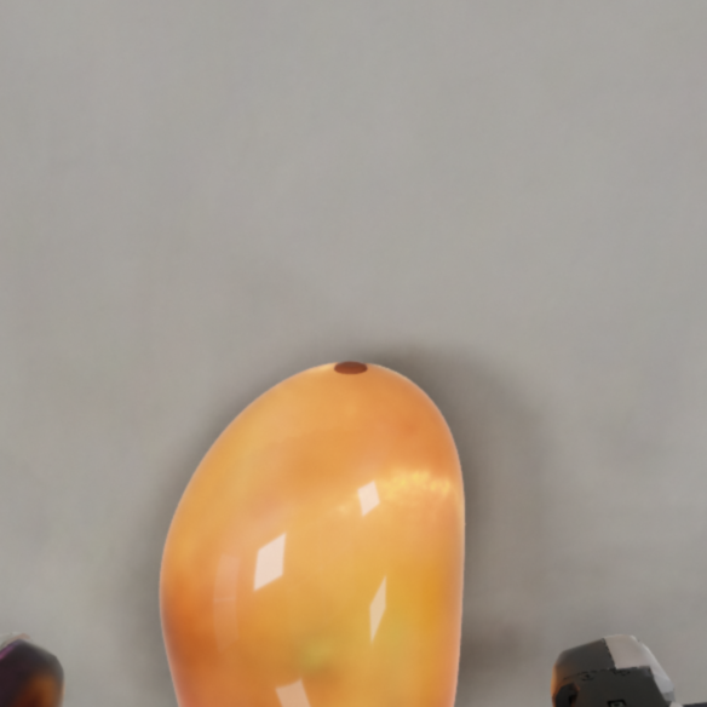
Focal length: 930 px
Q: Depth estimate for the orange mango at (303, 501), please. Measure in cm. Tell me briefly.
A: The orange mango at (303, 501) sits about 17.7 cm away.
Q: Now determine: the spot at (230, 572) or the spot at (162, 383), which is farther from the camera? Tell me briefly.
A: The spot at (162, 383), it's more distant.
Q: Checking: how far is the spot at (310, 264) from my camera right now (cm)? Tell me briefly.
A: Around 21.8 cm.
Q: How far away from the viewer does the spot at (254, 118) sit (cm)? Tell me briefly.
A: The spot at (254, 118) sits about 21.2 cm away.
